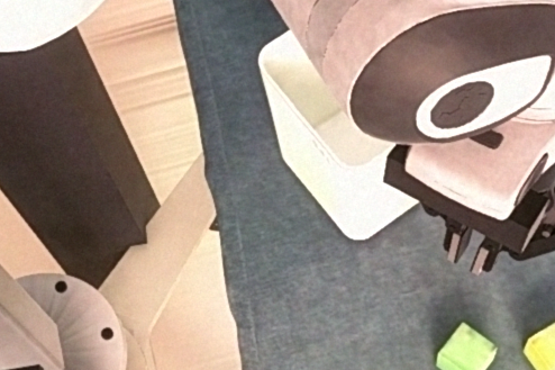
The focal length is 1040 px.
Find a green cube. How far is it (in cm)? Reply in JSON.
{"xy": [475, 351], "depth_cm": 85.0}
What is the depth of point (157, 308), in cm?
150.0
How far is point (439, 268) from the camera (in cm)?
91.8
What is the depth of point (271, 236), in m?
0.941
